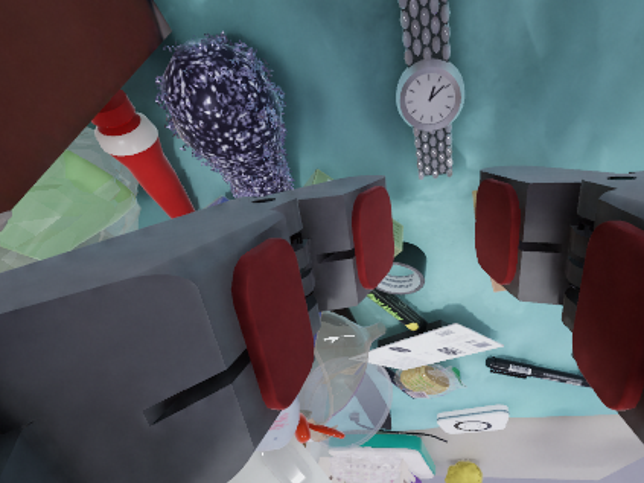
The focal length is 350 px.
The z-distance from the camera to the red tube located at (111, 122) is 0.175 m.
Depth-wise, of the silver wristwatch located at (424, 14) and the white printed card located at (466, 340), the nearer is the silver wristwatch.
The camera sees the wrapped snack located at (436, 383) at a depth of 0.312 m.
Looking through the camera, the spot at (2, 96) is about 0.105 m away.
